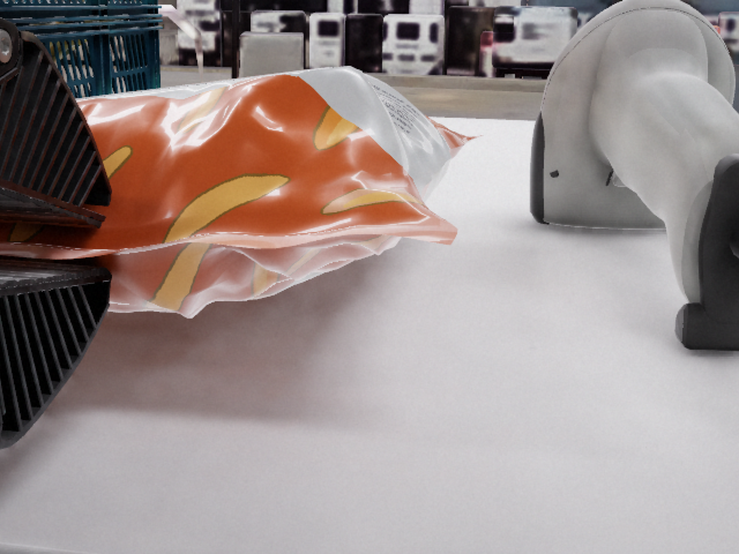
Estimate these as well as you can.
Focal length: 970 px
A string stretched from the light grey barcode scanner at x=687, y=165 to the spot at pixel x=179, y=298 would measure 5.2 in.
The estimated depth of the light grey barcode scanner at x=687, y=165 from the camera is 9.7 in.
The real-world distance between the spot at pixel x=419, y=519 and the spot at pixel x=449, y=504 is approximately 0.3 in.
